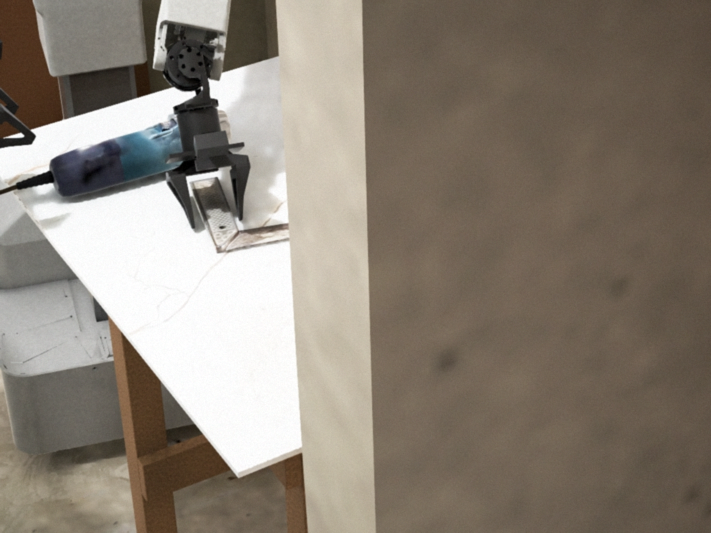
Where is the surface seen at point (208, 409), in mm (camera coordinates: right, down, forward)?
(-173, 168, 2028)

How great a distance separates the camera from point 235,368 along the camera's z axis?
82.24 inches

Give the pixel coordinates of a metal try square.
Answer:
(213,198)

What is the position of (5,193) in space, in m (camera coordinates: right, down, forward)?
(-0.674, -0.140, 3.324)

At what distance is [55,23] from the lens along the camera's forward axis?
2.843 meters

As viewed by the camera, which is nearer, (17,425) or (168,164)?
(168,164)

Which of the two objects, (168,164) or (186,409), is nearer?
(186,409)

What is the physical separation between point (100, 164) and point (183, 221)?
0.478 feet

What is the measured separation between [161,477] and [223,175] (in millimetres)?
618

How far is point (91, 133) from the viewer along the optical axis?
2.549 meters

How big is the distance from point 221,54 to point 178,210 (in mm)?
222

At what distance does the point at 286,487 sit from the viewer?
209.3 centimetres

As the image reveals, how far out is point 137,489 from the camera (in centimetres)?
286.1

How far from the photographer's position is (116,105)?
8.577 ft

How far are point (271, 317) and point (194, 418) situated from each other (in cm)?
21.0

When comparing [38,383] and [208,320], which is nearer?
[208,320]

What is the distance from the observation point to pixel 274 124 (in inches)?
100.73

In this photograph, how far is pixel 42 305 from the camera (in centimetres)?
326.6
